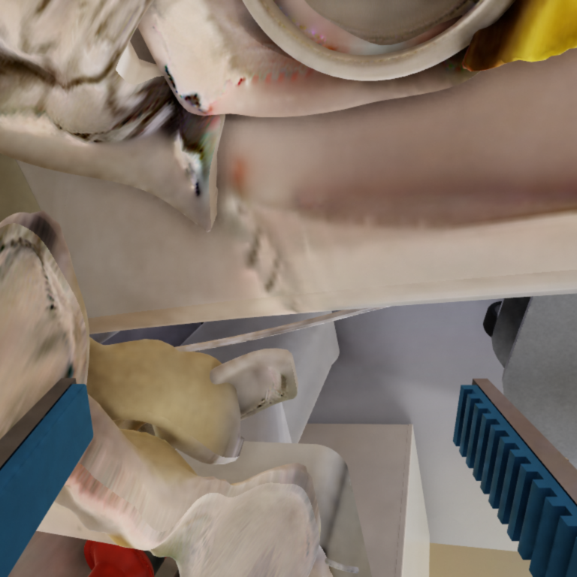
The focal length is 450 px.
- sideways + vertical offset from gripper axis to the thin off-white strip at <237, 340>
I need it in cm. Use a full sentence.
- It's 2.3 centimeters left and 5.6 centimeters down in the gripper's frame.
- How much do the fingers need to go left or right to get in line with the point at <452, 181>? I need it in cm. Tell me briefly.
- I'd say 6.8 centimeters right.
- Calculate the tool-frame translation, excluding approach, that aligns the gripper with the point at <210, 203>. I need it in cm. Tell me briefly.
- The gripper should go 2.7 centimeters left and 3.9 centimeters up.
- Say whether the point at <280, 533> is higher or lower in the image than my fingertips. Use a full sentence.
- In the image, the point at <280, 533> appears lower than the fingertips.
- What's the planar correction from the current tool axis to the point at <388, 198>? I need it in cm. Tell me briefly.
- Shift 4.6 centimeters right and 4.2 centimeters up.
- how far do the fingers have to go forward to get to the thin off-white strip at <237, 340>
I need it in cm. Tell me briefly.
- 16.2 centimeters forward.
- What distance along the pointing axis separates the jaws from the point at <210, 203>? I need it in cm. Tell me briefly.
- About 9.2 centimeters along the axis.
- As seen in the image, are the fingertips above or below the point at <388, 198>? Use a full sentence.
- The fingertips appear below the point at <388, 198> in the image.
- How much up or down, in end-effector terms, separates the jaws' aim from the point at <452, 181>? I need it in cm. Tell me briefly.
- 4.9 centimeters up in the wrist view.
